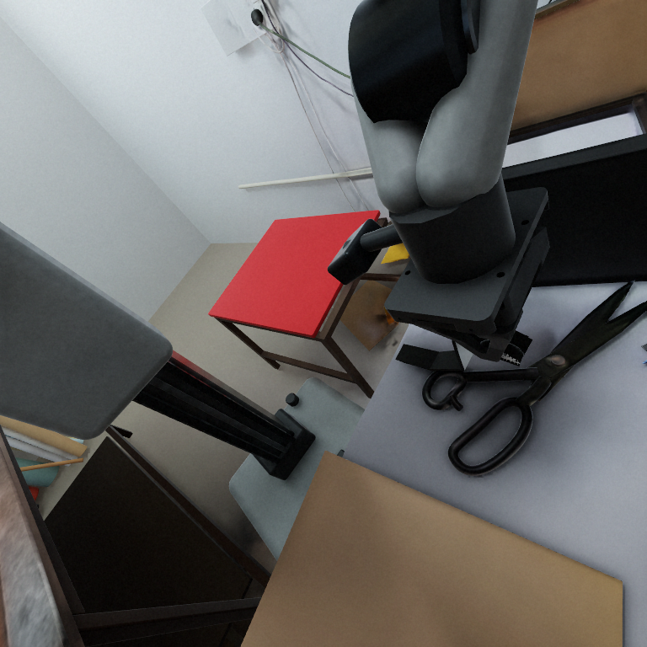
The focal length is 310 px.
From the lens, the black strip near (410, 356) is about 38 centimetres away.
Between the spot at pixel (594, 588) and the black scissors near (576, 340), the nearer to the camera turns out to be the spot at pixel (594, 588).
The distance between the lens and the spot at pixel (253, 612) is 66 centimetres.
